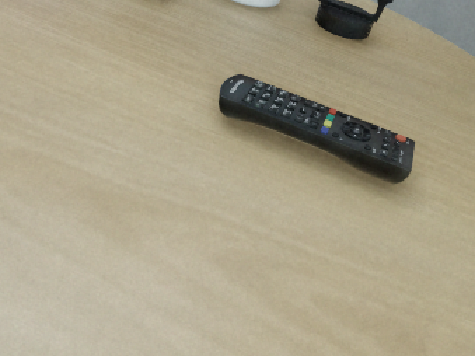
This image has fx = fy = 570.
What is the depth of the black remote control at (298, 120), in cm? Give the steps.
True size ≈ 15.7 cm
Edges: (220, 89), (411, 165)
Size in pixels = sqrt((411 - 220)^2 + (165 - 89)^2) = 206 px
Distance = focal length * true size / size in pixels = 570 * 15.7 / 206 = 43.4 cm
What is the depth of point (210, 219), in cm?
36.3
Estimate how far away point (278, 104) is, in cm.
45.3
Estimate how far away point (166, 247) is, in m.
0.335
